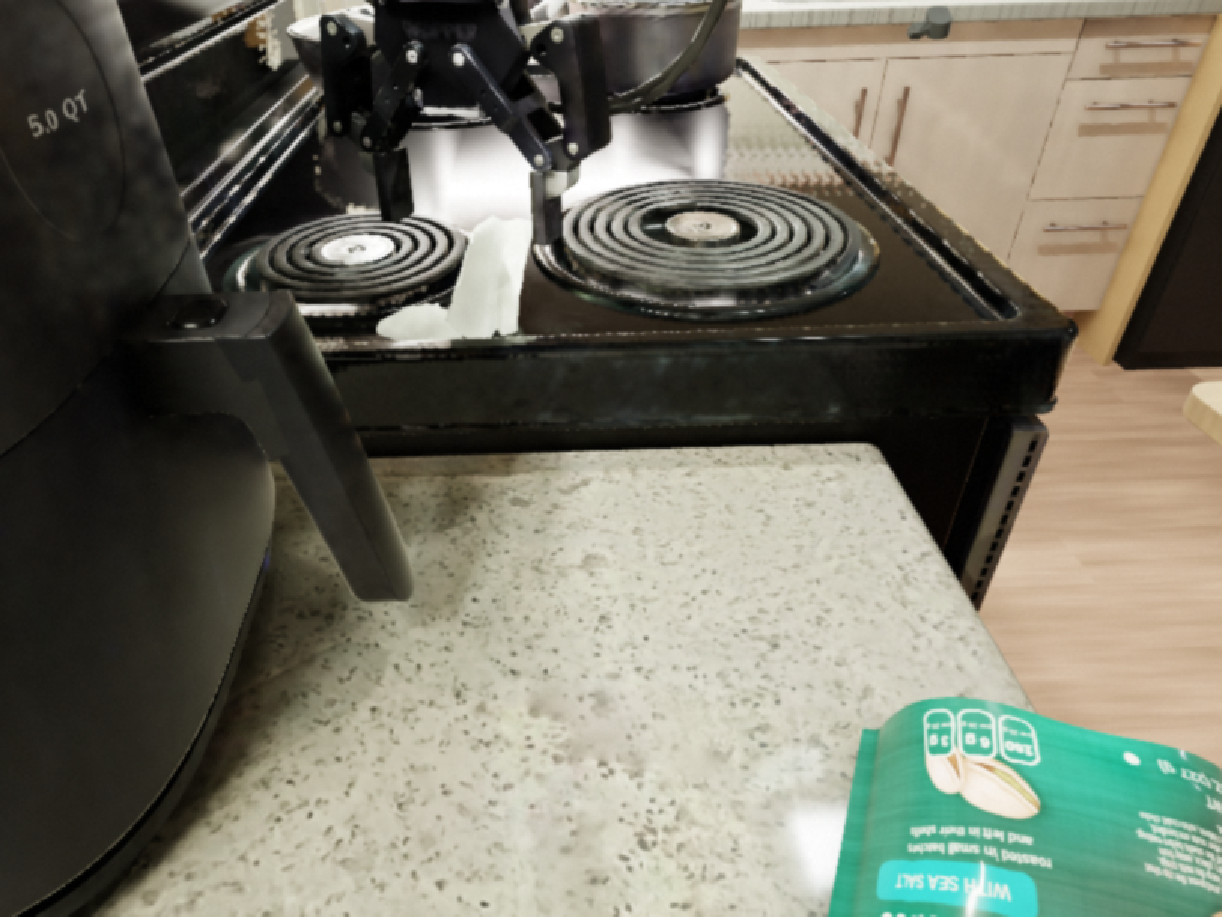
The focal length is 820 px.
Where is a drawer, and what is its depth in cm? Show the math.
Location: (1111, 47)
Opposite edges: (1074, 48), (1206, 44)
Apparent size = √((1206 - 1074)² + (48 - 44)²) = 132 px
True size ≈ 29.0 cm
Distance from the camera = focal length × true size / apparent size = 820 × 29.0 / 132 = 180.2 cm
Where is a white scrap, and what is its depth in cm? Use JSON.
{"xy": [498, 277], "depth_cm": 46.8}
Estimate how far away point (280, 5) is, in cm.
94.3
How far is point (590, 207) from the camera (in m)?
0.60
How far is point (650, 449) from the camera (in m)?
0.46
